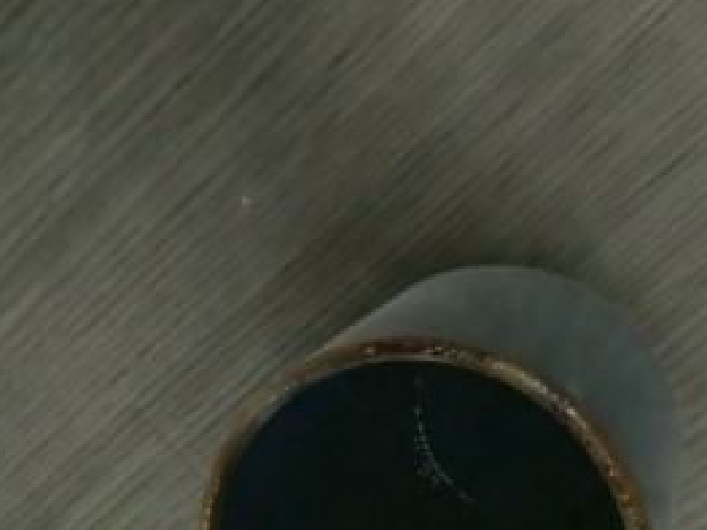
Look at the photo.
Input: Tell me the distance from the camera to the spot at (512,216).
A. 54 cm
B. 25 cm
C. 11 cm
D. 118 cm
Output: B
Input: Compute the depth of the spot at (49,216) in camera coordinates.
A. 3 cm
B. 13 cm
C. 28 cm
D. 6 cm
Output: C
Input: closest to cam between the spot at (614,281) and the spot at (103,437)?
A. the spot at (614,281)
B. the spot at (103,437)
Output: A
